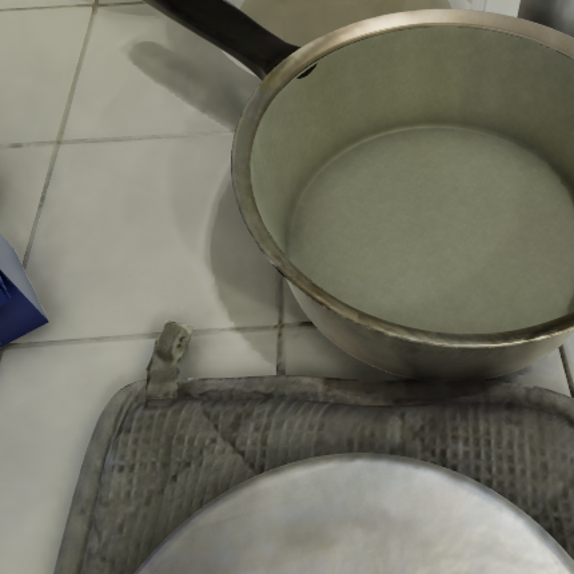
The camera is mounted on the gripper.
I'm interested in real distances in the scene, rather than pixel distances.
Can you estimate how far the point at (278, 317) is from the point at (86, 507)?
Approximately 9.6 cm

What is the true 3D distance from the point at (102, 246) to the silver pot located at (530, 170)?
Approximately 19.9 cm

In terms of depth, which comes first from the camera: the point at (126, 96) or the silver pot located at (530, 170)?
The silver pot located at (530, 170)

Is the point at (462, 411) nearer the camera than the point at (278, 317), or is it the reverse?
The point at (462, 411)

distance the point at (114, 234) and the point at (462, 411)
Approximately 17.3 cm

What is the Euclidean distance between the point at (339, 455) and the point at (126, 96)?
Approximately 23.4 cm

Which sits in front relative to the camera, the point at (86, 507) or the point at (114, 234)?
The point at (86, 507)

